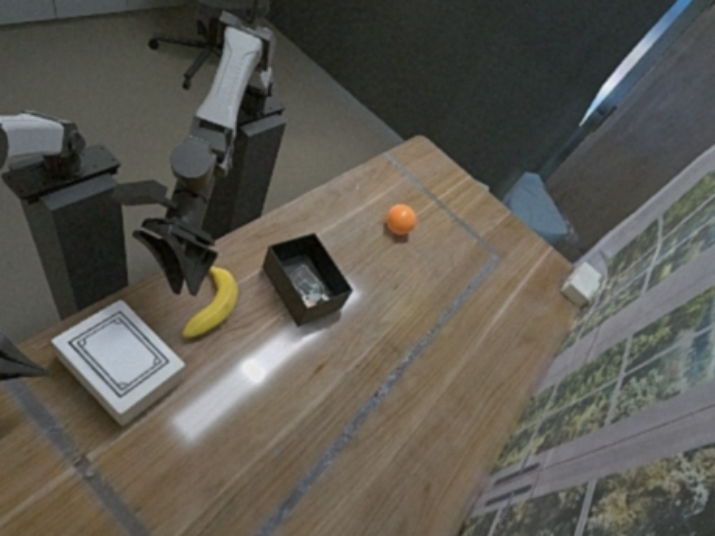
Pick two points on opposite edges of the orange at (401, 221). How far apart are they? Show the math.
True span ≈ 7.5 cm
Edges: (401, 204), (401, 233)
Span in pixels = 233 - 204 = 29 px
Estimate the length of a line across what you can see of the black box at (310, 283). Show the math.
True span ≈ 18.0 cm
Edges: (285, 241), (328, 314)
Span in pixels = √((328 - 285)² + (314 - 241)²) = 85 px
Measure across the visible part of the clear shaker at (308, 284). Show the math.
True span ≈ 8.0 cm
Edges: (294, 270), (321, 297)
Span in pixels = √((321 - 294)² + (297 - 270)²) = 38 px
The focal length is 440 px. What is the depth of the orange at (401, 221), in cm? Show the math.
Depth = focal length · true span / span in pixels = 440 · 7.5 / 29 = 113.8 cm
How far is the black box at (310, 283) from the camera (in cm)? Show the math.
Depth = focal length · true span / span in pixels = 440 · 18.0 / 85 = 93.2 cm
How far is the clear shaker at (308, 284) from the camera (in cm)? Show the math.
Depth = focal length · true span / span in pixels = 440 · 8.0 / 38 = 92.6 cm
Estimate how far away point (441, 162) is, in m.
1.438
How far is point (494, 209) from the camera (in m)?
1.399
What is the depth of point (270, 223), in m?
1.034
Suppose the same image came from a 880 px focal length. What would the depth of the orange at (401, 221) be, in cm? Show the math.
Depth = focal length · true span / span in pixels = 880 · 7.5 / 29 = 227.6 cm
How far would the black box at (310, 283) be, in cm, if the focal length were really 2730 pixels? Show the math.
Depth = focal length · true span / span in pixels = 2730 · 18.0 / 85 = 578.1 cm
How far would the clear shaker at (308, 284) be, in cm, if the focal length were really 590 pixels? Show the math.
Depth = focal length · true span / span in pixels = 590 · 8.0 / 38 = 124.2 cm
